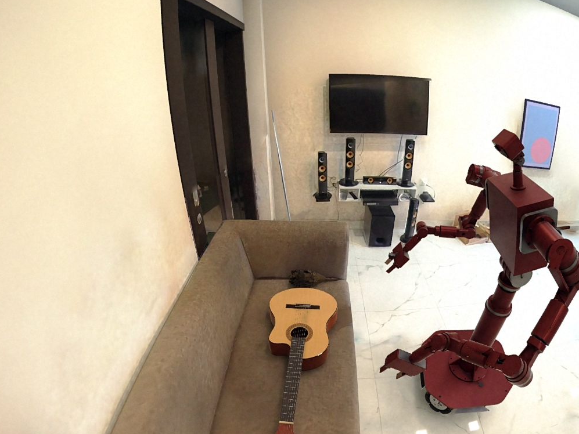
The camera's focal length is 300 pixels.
Q: Between the dark door at pixel column 191, row 129 and point column 261, row 223, what's the distance?
A: Roughly 71 cm in a straight line.
Q: In this image, which is closer: the dark door at pixel column 191, row 129 or the tower loudspeaker at pixel column 412, row 223?
A: Going with the dark door.
Q: Which is closest to the camera between the feather duster at pixel column 298, row 278 and point column 313, row 400?
A: Point column 313, row 400 is closer to the camera.
Q: Is the subwoofer at pixel column 378, row 220 nearer than 200 cm to the camera or not? Write 1 for yes and 0 for no.
A: 0
Q: Next, the distance between the feather duster at pixel column 298, row 278 and the tower loudspeaker at pixel column 412, row 223.
A: About 167 cm, straight-line.
Q: Of point column 157, row 346 and point column 468, row 364, which lies nearer to the camera?
A: That's point column 157, row 346.
Q: How much extra depth does point column 426, row 233 have over point column 216, row 405?
A: 38 cm.
Q: What's farther from the viewpoint: point column 192, row 0 or point column 261, row 223?
A: The farther one is point column 261, row 223.
